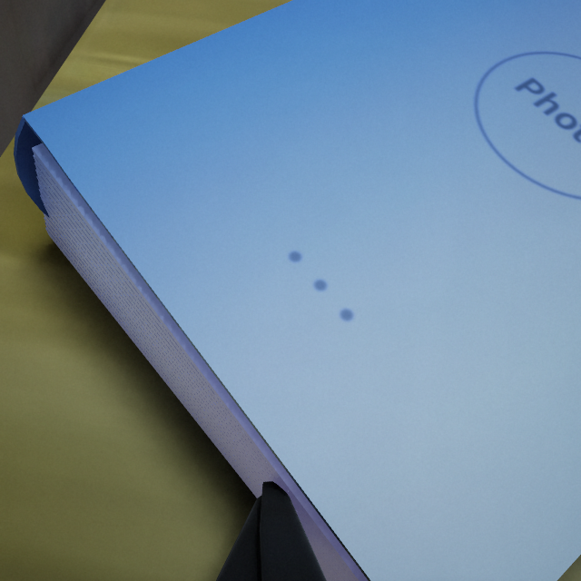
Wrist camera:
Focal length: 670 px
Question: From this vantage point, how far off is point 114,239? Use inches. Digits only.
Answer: 4.6

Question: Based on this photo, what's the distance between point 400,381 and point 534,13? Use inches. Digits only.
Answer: 4.2

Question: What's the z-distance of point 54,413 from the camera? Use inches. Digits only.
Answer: 5.3

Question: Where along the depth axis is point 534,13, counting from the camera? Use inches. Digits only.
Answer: 6.3

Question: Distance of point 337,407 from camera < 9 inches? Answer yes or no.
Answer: Yes.

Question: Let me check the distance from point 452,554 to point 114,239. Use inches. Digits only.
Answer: 2.9

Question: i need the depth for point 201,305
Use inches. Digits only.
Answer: 4.4

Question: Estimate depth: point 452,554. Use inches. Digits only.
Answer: 3.7

